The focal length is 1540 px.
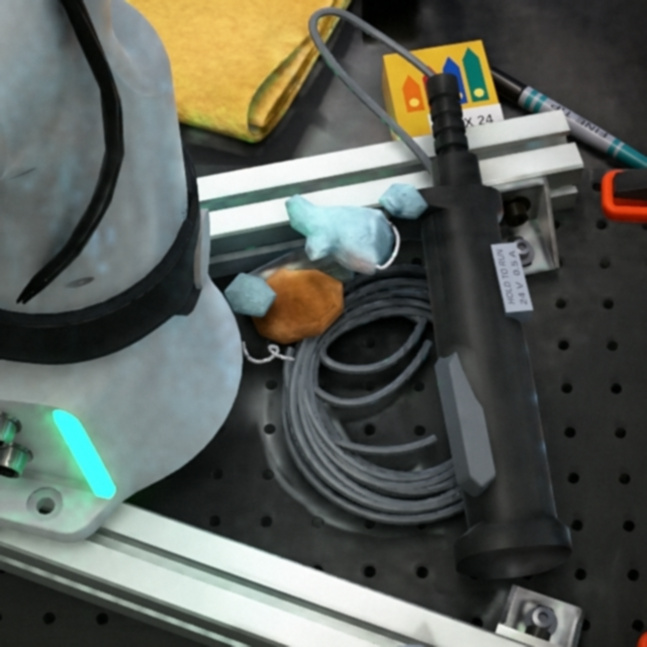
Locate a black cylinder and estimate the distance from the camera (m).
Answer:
[492,297], 0.746 m

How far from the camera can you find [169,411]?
69.5cm

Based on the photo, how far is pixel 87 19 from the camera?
1.375 ft

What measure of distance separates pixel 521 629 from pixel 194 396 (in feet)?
0.62

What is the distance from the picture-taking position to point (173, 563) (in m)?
0.71

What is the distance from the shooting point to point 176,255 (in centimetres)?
61.9

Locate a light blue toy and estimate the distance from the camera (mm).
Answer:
(336, 248), 758 mm

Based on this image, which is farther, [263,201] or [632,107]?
[632,107]

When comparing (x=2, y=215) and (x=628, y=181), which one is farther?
(x=628, y=181)

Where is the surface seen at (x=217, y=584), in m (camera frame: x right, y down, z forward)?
(-0.049, 0.121, 0.710)

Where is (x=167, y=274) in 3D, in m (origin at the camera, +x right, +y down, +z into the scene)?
(-0.063, -0.020, 0.616)

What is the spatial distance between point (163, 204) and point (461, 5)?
407 mm

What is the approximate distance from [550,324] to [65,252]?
1.113 feet

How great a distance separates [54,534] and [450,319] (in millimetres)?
213

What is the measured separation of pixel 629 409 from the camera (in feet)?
2.58

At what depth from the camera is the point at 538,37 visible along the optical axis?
0.93 meters

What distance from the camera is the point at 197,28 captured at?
2.958 feet

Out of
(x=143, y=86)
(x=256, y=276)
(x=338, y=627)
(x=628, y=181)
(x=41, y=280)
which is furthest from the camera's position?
(x=628, y=181)

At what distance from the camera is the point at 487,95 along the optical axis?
86.8 cm
